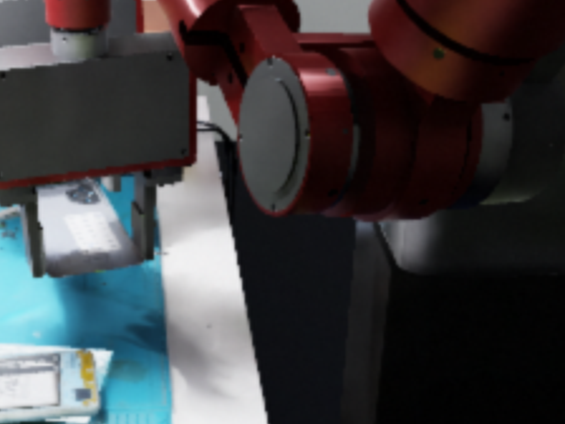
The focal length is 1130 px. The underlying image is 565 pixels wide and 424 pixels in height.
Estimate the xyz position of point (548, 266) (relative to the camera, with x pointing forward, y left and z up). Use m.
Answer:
(0.873, -0.197, -0.042)

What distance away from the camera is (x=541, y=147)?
0.576 m

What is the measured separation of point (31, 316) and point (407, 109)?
0.416 meters

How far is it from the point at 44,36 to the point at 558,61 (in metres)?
0.420

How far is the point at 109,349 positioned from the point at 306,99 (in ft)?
1.165

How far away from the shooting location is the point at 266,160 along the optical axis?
0.550 meters

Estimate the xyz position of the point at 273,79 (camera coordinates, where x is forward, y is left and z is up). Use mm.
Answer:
(539, 5, 62)

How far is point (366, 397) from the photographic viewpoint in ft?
3.143

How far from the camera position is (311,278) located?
2.462 metres

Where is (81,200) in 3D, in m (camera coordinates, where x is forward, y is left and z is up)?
(0.899, 0.161, 0.009)

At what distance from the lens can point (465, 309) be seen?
34.28 inches

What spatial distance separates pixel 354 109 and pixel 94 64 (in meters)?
0.257

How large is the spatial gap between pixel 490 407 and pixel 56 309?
35.3 cm

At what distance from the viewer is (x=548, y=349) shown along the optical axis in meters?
0.896

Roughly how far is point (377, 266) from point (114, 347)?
0.228 m

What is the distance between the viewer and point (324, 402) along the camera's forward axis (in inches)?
80.69

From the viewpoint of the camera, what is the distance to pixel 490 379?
2.961ft

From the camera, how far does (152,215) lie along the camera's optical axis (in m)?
0.804
